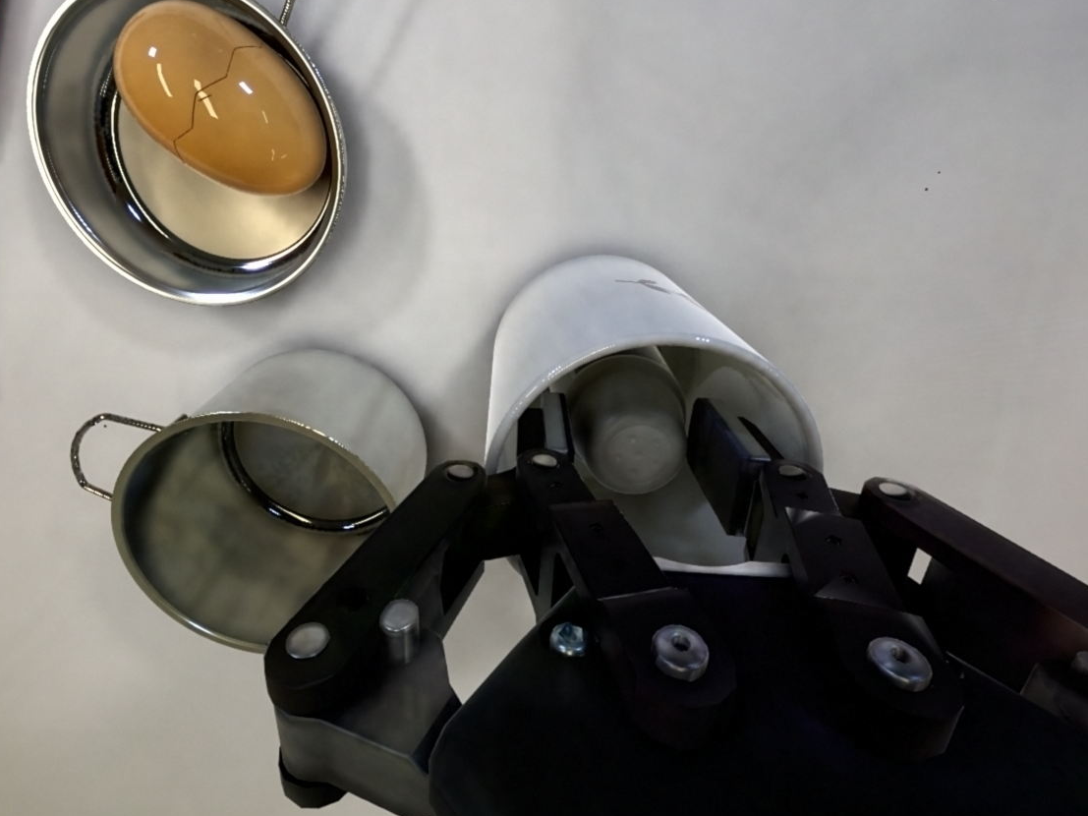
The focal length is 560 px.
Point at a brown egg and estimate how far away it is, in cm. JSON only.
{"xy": [261, 113], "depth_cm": 15.9}
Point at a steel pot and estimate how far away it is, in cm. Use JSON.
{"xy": [275, 440], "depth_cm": 24.4}
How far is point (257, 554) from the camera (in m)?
0.23
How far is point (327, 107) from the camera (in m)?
0.17
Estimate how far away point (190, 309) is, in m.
0.22
